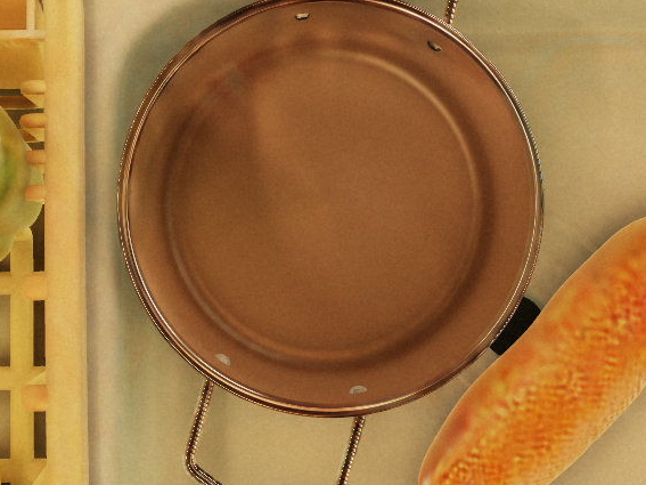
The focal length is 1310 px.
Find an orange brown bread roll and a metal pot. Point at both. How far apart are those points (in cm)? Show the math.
Orange brown bread roll: pixel (459, 475), depth ≈ 32.9 cm
Metal pot: pixel (275, 208), depth ≈ 35.8 cm
Offset across the image ≈ 8.1 cm
Depth offset = 35.8 - 32.9 = 2.9 cm
Total distance = √(offset across the image² + depth offset²) = √(8.1² + 2.9²) = 8.6 cm
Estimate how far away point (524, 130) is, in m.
0.295
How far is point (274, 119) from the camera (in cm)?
35.9
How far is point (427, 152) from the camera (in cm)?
35.9
